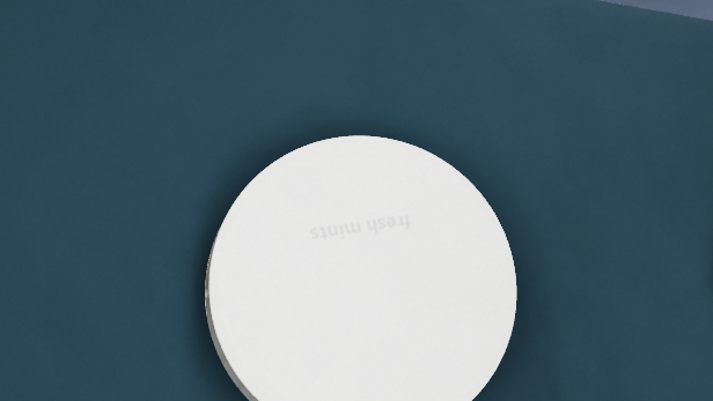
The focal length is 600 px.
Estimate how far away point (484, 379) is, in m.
0.145
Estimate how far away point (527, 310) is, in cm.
17.7
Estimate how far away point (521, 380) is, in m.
0.172
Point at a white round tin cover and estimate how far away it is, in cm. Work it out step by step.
Location: (402, 274)
Edge pixels: (209, 290), (515, 290)
Size in pixels = 515 - 209 = 306 px
Actual size ~ 7.3 cm
Depth = focal length * actual size / size in pixels = 600 * 7.3 / 306 = 14.3 cm
